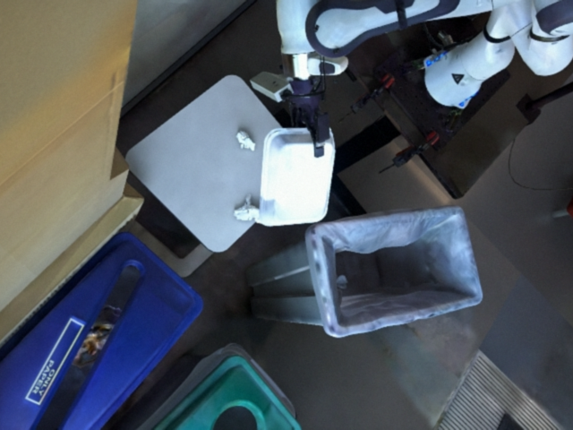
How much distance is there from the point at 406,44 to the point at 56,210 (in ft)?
3.868

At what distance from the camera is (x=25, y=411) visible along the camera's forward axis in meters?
1.088

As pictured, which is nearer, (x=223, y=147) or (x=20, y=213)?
(x=20, y=213)

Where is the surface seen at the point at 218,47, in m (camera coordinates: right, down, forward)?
(-0.285, -0.699, 2.129)

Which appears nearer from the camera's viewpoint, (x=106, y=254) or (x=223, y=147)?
(x=106, y=254)

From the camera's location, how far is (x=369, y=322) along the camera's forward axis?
130.4 cm

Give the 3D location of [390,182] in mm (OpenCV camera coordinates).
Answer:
(474, -149, 2313)

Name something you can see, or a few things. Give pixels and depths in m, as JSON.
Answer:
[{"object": "container", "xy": [294, 190], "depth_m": 1.120}, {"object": "green lid", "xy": [235, 370], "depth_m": 1.243}, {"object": "blue slotted lid", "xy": [47, 335], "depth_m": 1.112}, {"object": "bin liner", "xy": [423, 262], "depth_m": 1.533}]

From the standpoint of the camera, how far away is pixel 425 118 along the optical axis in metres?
1.499

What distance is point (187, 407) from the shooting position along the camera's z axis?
1.200 m

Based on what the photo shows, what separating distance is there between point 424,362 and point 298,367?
0.590m

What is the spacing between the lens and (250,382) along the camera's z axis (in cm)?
125.5

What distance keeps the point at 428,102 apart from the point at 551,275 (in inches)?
60.18

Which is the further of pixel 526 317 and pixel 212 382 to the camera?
pixel 526 317

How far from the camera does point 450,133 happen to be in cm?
152.2

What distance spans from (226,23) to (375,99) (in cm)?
94.2

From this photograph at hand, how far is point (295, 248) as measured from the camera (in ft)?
4.791

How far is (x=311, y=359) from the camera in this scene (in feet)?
6.631
